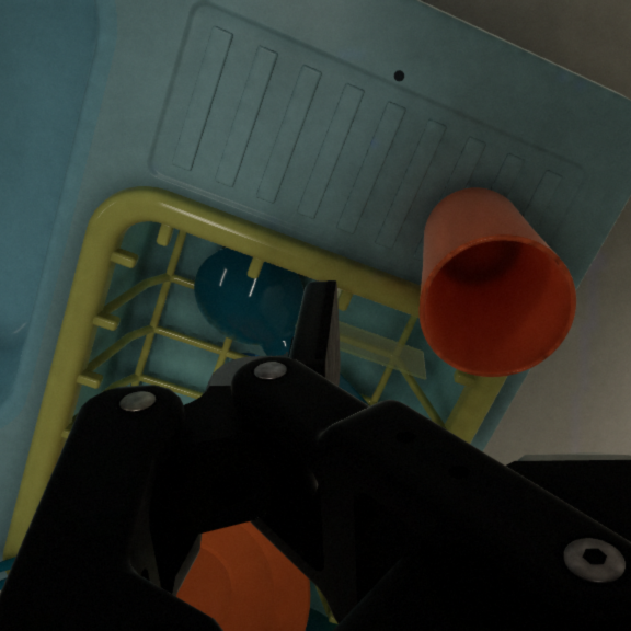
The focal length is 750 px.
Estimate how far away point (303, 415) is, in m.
0.102
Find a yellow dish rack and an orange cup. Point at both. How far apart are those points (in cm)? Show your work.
Yellow dish rack: pixel (109, 243), depth ~ 23.7 cm
Orange cup: pixel (486, 316), depth ~ 23.0 cm
Offset across the image ~ 12.0 cm
Depth offset = 23.7 - 23.0 = 0.7 cm
Straight-line distance = sqrt(offset across the image**2 + depth offset**2) = sqrt(12.0**2 + 0.7**2) = 12.0 cm
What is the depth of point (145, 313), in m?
0.309
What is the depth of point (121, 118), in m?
0.227
